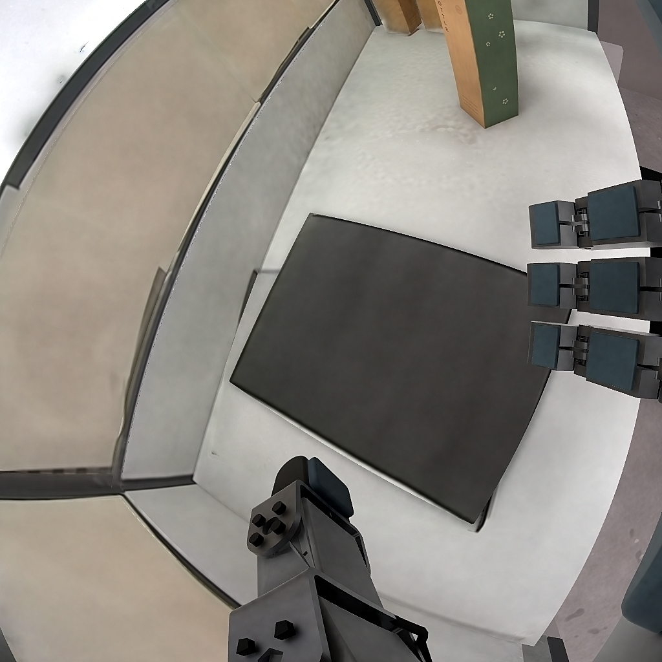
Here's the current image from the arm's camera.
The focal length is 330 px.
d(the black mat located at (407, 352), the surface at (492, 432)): 12.0 cm
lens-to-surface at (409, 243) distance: 36.6 cm
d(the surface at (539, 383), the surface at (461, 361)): 8.3 cm
